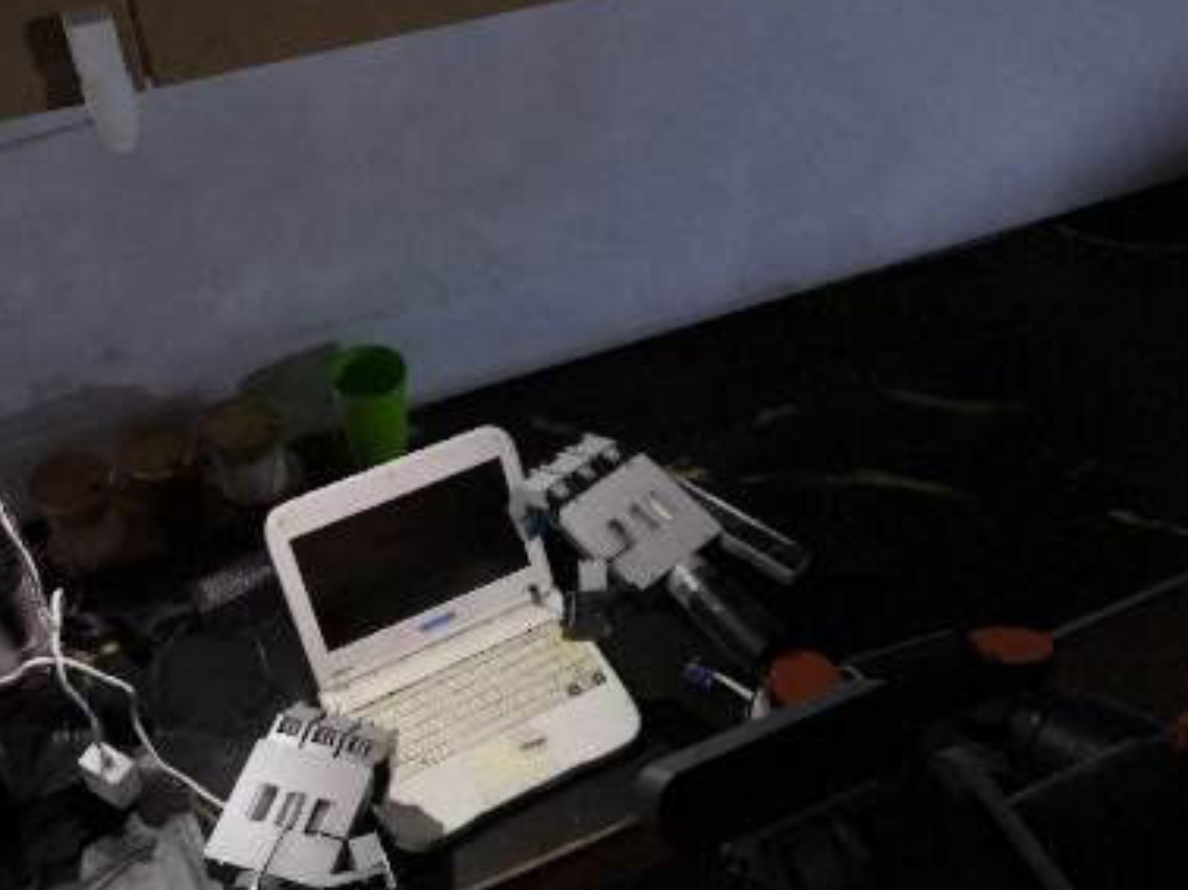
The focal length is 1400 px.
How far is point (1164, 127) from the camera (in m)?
2.020
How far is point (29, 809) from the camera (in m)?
1.303
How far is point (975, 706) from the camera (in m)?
1.266
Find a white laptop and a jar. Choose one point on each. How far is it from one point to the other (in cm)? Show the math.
White laptop: at (397, 592), depth ≈ 142.1 cm
Jar: at (99, 539), depth ≈ 150.5 cm
Offset across the image ≈ 34.0 cm
Depth offset = 150.5 - 142.1 = 8.4 cm
Total distance = √(offset across the image² + depth offset²) = √(34.0² + 8.4²) = 35.0 cm
